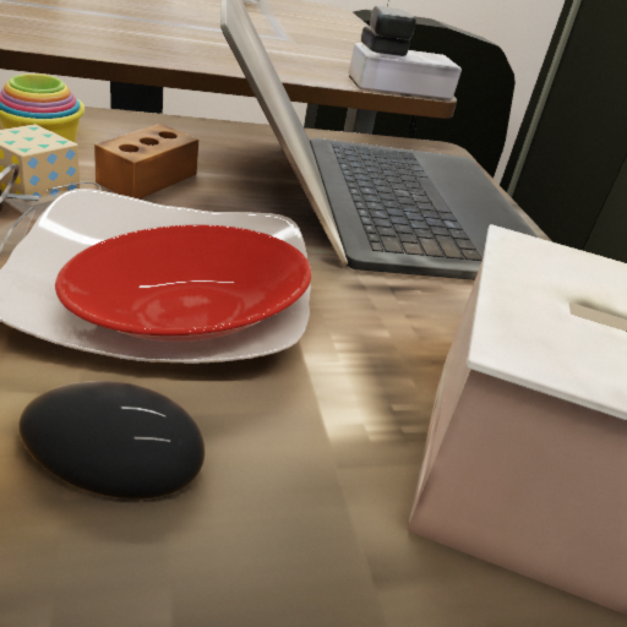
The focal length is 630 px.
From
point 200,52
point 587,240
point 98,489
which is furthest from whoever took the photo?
point 587,240

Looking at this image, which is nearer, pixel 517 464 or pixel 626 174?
pixel 517 464

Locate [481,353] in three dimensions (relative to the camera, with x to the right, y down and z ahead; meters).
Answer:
(0.071, 0.017, 0.265)

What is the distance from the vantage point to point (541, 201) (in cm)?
257.8

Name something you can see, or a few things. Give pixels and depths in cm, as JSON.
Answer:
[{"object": "black mouse", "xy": [131, 450], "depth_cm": 30.1}, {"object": "brown toy brick", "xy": [119, 164], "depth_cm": 57.4}, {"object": "laptop", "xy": [405, 230], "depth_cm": 60.6}, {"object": "black block", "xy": [387, 26], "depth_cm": 82.1}, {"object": "red bowl", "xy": [119, 296], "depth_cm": 43.4}]

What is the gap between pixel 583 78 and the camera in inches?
92.34

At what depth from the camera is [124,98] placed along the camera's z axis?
67.88 inches

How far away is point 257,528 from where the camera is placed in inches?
12.37

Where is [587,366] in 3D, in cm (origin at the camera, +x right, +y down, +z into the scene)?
(11.8, 2.3, 27.0)

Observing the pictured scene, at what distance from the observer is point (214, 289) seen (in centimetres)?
46.9

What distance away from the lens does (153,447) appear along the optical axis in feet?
0.996

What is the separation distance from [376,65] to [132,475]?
702mm

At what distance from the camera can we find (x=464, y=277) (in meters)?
0.565

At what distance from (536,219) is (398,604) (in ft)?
8.322

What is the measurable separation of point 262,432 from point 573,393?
182mm

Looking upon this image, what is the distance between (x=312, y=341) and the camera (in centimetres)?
45.2

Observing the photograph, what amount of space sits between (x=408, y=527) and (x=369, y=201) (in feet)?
1.303

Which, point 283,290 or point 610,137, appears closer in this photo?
point 283,290
